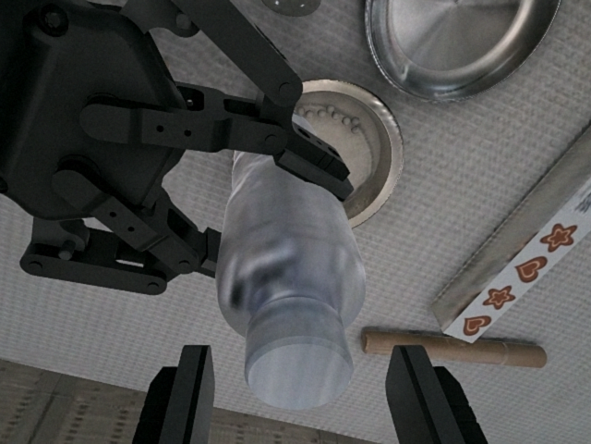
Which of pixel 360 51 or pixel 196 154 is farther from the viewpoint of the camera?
pixel 196 154

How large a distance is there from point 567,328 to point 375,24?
0.436 metres

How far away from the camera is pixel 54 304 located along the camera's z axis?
43.2 cm

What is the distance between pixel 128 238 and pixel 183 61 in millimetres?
208

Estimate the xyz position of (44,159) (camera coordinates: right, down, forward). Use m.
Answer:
(-0.087, -0.022, 0.134)

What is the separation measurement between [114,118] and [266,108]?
2.02 inches

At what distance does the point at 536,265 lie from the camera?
39.1cm

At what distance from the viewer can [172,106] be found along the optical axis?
134 millimetres

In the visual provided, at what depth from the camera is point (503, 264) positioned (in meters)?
0.393

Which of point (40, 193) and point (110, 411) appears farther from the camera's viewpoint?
point (110, 411)

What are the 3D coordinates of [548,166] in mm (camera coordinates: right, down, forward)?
(234, -51, 384)

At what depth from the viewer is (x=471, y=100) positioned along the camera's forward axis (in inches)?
13.58

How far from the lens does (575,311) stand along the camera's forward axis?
48.9cm

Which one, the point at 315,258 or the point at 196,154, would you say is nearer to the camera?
the point at 315,258

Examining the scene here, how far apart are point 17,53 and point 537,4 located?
34.5 cm

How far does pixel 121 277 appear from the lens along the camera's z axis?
0.555ft

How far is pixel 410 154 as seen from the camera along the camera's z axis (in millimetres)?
367
